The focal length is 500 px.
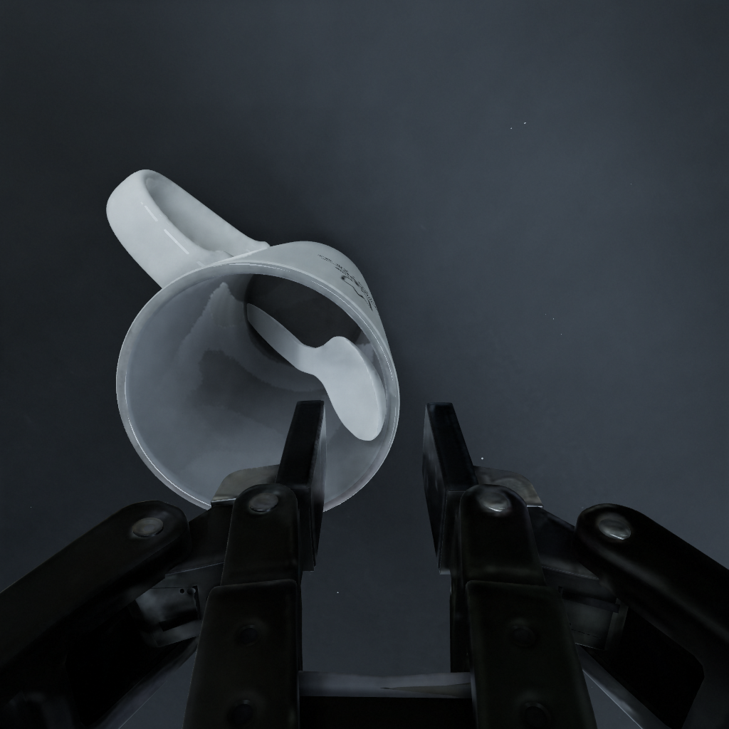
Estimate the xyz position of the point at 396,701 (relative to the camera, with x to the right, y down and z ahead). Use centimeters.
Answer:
(0.4, 3.9, 5.9)

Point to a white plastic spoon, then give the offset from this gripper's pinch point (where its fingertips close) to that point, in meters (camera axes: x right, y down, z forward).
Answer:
(358, 401), offset (-0.004, -0.007, 0.039)

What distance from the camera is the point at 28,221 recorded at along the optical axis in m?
0.26

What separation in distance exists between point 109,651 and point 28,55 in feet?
0.87

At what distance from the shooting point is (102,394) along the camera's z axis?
28.9 centimetres

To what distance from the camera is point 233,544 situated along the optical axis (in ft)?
0.26

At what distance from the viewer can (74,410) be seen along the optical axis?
0.29 metres

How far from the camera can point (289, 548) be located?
0.255 ft

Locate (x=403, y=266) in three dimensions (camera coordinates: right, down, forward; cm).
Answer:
(2.0, -5.1, 26.3)

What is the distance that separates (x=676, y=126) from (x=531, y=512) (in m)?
0.23

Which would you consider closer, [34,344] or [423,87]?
[423,87]

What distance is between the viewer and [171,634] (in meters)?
0.09

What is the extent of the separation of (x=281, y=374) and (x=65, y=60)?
175 millimetres

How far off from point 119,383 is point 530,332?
20.7 cm

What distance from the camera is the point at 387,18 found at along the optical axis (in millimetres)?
225

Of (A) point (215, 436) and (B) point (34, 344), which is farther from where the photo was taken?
(B) point (34, 344)

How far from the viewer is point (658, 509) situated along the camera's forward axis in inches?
12.33
